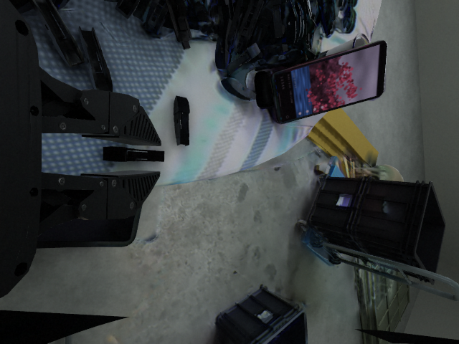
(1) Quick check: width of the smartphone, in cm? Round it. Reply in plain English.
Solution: Around 8 centimetres, I'd say.
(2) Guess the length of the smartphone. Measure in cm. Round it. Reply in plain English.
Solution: About 16 centimetres, I think.
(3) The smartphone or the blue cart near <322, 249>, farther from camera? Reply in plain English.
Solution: The blue cart.
